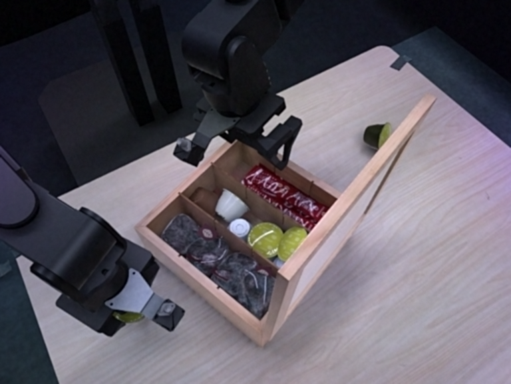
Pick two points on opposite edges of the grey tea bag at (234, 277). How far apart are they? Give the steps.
Physical size ~ 5.7 cm
Endpoints: (223, 288), (255, 260)
Size in the image = sqrt((255 - 223)**2 + (288 - 260)**2) = 43 px
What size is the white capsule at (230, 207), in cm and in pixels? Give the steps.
Physical size ~ 4.3 cm
Endpoints: (220, 197), (240, 217)
Size in the image = sqrt((240 - 220)**2 + (217 - 197)**2) = 28 px
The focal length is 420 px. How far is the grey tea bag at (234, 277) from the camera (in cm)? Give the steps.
Distance from the camera = focal length * physical size / size in the image = 420 * 5.7 / 43 = 55.7 cm
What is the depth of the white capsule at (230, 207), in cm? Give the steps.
Distance from the camera = focal length * physical size / size in the image = 420 * 4.3 / 28 = 64.5 cm
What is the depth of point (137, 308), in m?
0.45
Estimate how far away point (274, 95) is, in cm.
50.8
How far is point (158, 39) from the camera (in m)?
1.06
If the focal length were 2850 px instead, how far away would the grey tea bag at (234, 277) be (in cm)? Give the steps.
Distance from the camera = focal length * physical size / size in the image = 2850 * 5.7 / 43 = 377.8 cm
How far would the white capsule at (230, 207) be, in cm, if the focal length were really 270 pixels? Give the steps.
Distance from the camera = focal length * physical size / size in the image = 270 * 4.3 / 28 = 41.5 cm
